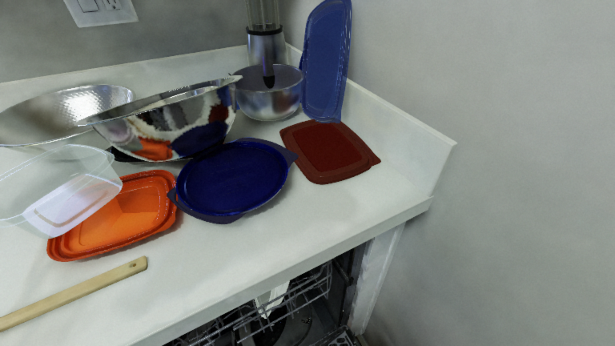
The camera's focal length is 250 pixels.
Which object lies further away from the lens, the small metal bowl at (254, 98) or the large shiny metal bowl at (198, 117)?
The small metal bowl
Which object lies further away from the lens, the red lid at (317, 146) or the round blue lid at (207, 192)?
The red lid
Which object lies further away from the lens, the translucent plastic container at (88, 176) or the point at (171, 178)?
The point at (171, 178)
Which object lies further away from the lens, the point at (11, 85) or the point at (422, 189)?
The point at (11, 85)
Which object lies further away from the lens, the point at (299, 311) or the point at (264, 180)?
The point at (299, 311)
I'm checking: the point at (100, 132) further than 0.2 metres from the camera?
Yes
